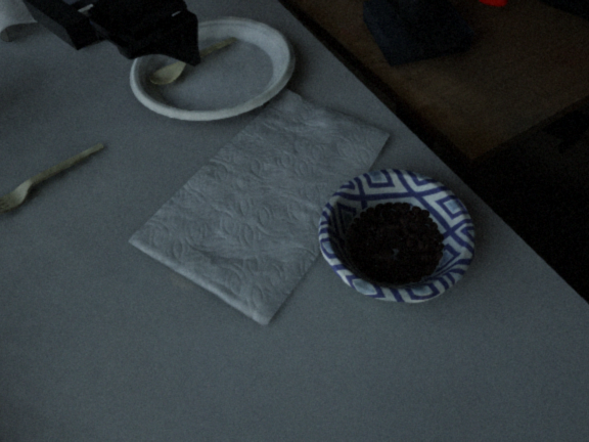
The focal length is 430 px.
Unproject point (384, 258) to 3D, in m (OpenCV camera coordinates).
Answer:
(0.091, 0.037, 0.427)

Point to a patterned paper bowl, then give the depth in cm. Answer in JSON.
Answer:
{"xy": [331, 245], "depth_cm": 40.8}

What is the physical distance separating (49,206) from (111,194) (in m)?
0.07

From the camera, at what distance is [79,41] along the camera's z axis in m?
0.46

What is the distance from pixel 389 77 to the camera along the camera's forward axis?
68.1cm

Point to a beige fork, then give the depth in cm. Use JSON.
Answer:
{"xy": [16, 195], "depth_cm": 51.7}

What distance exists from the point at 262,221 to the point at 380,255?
0.13 meters

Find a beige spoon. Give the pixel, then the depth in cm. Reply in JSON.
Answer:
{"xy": [166, 77], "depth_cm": 61.9}

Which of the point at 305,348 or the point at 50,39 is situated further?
the point at 50,39

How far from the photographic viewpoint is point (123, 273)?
453 mm

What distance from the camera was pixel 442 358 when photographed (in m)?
0.37

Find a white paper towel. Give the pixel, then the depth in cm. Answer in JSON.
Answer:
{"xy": [243, 228], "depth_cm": 46.8}

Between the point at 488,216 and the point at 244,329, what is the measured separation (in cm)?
27.8

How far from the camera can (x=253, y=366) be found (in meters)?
0.39

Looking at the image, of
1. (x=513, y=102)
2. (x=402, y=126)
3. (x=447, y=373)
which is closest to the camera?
(x=447, y=373)

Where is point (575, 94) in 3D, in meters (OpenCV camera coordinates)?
(0.424, -0.191, 0.623)

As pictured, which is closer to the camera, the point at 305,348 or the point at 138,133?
the point at 305,348

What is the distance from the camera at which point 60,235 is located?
486mm

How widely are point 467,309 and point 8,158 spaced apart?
55.7 centimetres

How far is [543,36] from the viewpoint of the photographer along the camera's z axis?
0.71 m

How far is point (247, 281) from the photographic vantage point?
1.408ft
